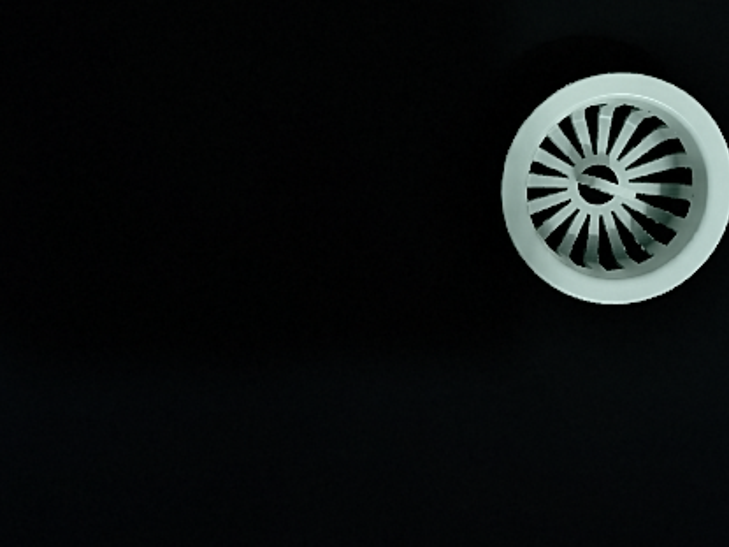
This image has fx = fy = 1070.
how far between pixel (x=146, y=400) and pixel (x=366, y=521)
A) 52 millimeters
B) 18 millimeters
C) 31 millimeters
A
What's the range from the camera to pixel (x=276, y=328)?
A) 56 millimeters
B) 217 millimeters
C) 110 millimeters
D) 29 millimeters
B
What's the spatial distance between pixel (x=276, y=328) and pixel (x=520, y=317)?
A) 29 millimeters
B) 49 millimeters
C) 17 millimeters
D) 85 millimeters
B
